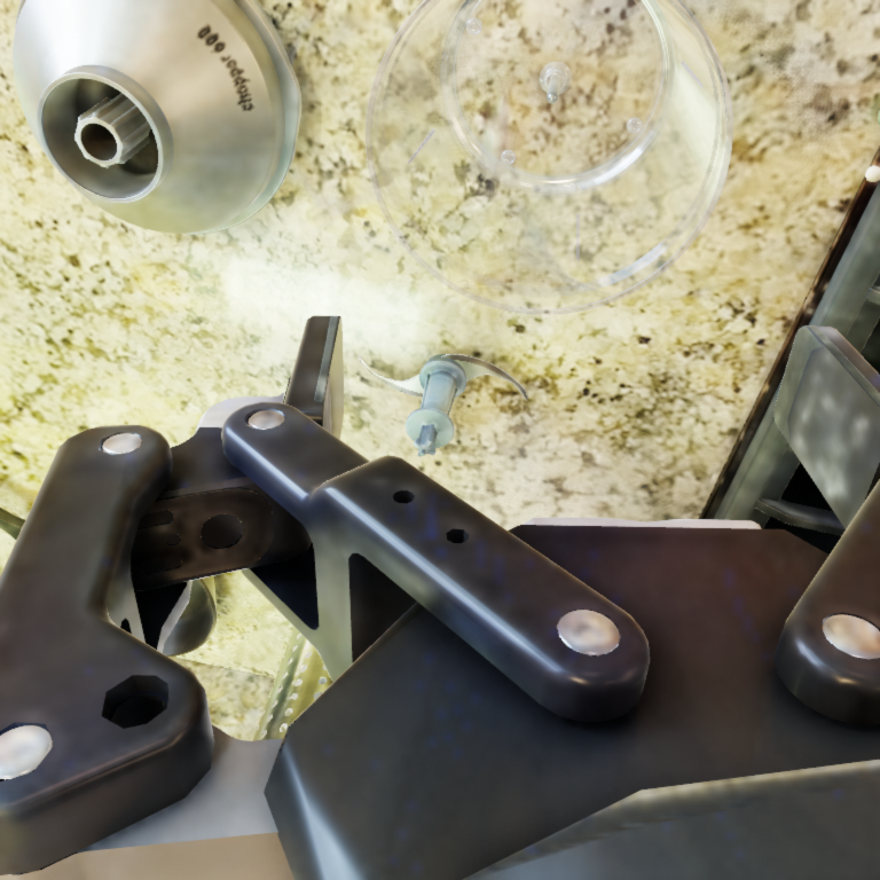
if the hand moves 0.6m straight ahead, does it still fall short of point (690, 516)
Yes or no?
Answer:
No.
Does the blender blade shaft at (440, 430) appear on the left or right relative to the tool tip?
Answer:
Left.
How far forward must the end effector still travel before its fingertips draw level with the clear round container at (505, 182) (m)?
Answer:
About 0.262m.
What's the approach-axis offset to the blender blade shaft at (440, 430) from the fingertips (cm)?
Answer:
About 23.4cm.
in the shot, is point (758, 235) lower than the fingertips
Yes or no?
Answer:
No.
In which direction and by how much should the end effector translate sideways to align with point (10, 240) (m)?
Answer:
Left: 0.274m.
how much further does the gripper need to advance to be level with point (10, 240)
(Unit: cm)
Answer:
About 32.9cm.
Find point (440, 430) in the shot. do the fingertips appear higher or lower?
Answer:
Higher.
